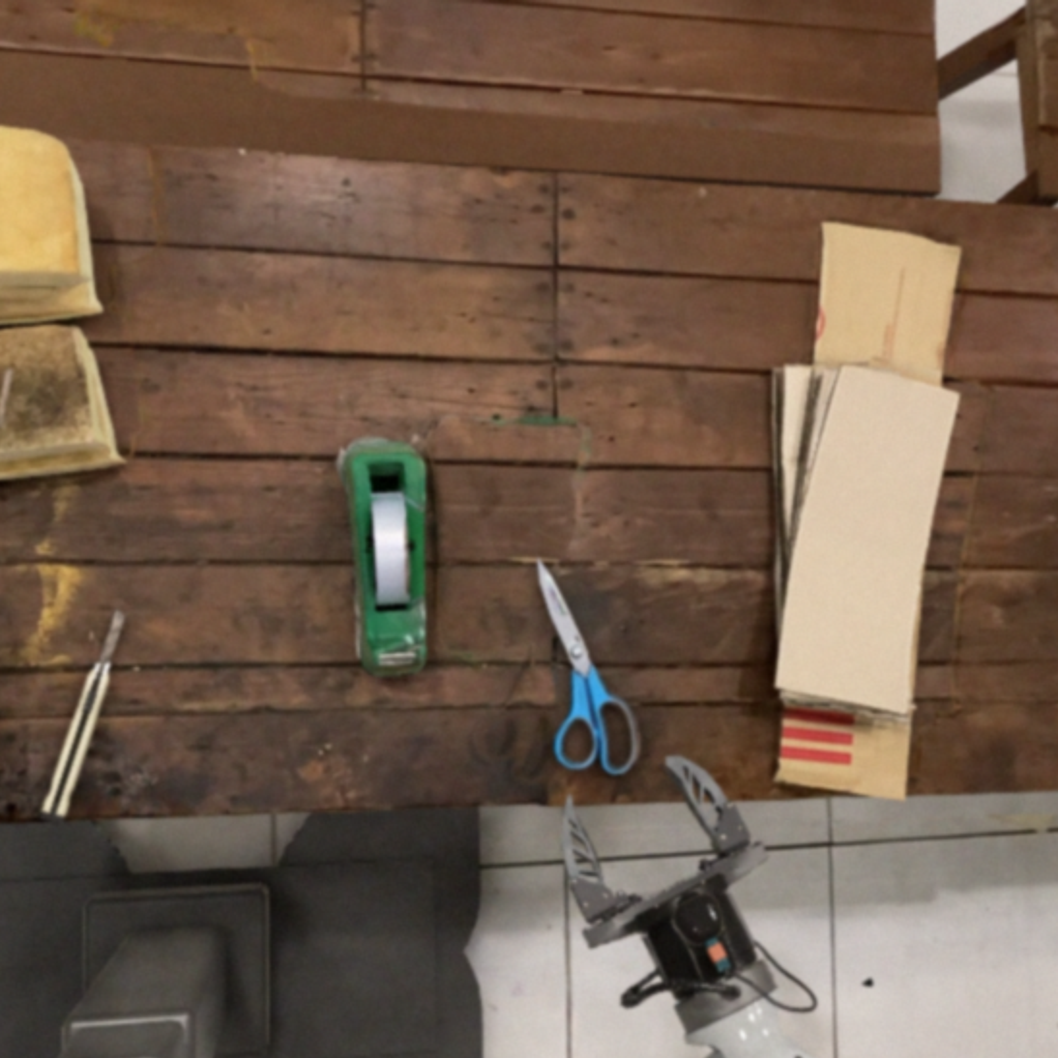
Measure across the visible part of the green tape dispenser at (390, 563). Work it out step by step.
Actual span ~ 22.4 cm
Edges: (377, 437), (403, 674)
Span in the image = sqrt((403 - 377)**2 + (674 - 437)**2) = 238 px
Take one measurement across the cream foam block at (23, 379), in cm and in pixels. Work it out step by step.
Actual span ~ 10.4 cm
Edges: (17, 329), (33, 456)
Span in the image = sqrt((33 - 17)**2 + (456 - 329)**2) = 128 px
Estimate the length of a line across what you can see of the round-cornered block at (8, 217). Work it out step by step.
Actual span ~ 12.3 cm
Edges: (8, 127), (8, 285)
Span in the image = 285 - 127 = 158 px
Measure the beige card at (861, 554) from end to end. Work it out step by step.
Actual span ~ 31.9 cm
Edges: (838, 699), (891, 375)
Span in the image = sqrt((891 - 838)**2 + (699 - 375)**2) = 328 px
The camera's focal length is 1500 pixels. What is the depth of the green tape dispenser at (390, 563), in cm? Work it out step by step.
Distance = focal length * actual span / span in the image = 1500 * 22.4 / 238 = 141.2 cm
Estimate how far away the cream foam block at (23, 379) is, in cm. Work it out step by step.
Distance = focal length * actual span / span in the image = 1500 * 10.4 / 128 = 121.9 cm
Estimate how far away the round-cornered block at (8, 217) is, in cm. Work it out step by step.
Distance = focal length * actual span / span in the image = 1500 * 12.3 / 158 = 116.8 cm
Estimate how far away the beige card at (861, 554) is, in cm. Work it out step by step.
Distance = focal length * actual span / span in the image = 1500 * 31.9 / 328 = 145.9 cm
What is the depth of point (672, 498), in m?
1.442
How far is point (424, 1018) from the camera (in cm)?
202.1
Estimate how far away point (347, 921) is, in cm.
200.7
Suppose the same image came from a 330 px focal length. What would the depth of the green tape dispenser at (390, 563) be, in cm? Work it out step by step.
Distance = focal length * actual span / span in the image = 330 * 22.4 / 238 = 31.1 cm
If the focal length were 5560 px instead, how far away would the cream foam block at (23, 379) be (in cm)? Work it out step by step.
Distance = focal length * actual span / span in the image = 5560 * 10.4 / 128 = 451.8 cm
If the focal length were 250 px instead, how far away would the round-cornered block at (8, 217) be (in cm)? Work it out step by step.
Distance = focal length * actual span / span in the image = 250 * 12.3 / 158 = 19.5 cm
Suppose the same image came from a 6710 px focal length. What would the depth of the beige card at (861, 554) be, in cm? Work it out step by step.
Distance = focal length * actual span / span in the image = 6710 * 31.9 / 328 = 652.6 cm
